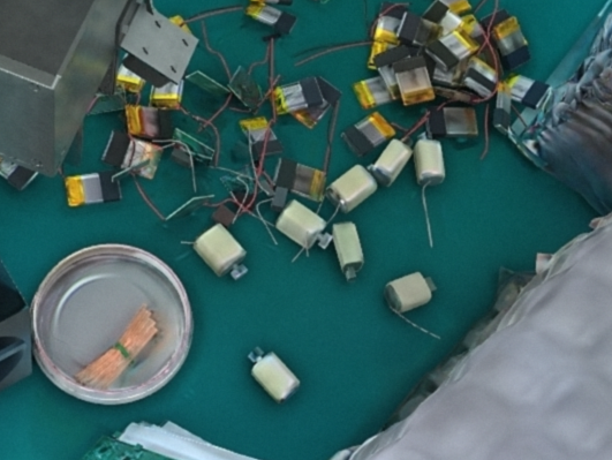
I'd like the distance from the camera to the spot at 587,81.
78.5 centimeters
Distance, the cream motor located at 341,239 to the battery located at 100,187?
14.6 centimeters
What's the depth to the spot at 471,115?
80.7 centimeters
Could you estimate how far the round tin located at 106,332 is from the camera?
71.2 centimeters
